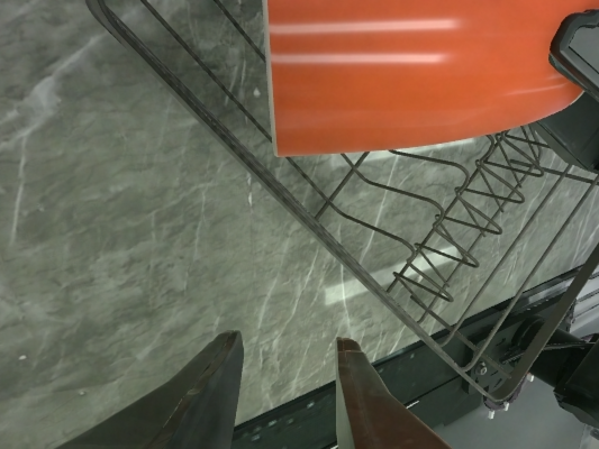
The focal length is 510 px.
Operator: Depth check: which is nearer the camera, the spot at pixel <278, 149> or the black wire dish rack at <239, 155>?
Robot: the spot at pixel <278, 149>
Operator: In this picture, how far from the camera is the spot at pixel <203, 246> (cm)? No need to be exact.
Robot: approx. 34 cm
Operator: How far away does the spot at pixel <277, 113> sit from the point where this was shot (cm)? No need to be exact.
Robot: approx. 15 cm
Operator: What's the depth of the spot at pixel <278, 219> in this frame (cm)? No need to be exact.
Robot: approx. 37 cm
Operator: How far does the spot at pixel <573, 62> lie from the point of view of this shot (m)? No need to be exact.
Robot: approx. 0.14 m
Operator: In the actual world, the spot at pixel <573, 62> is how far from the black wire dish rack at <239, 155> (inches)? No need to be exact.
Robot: approx. 5 in
